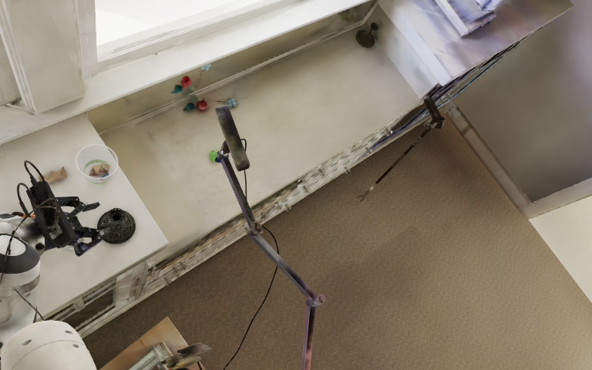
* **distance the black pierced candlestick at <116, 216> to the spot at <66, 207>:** 0.5 ft
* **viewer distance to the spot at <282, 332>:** 7.8 ft
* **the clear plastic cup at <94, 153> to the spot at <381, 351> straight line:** 6.2 ft
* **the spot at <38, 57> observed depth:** 3.3 ft
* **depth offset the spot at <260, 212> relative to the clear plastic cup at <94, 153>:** 2.0 ft
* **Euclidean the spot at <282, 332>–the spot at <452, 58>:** 5.0 ft
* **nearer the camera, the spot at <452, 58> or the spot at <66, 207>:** the spot at <66, 207>
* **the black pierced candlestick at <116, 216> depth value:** 3.9 ft
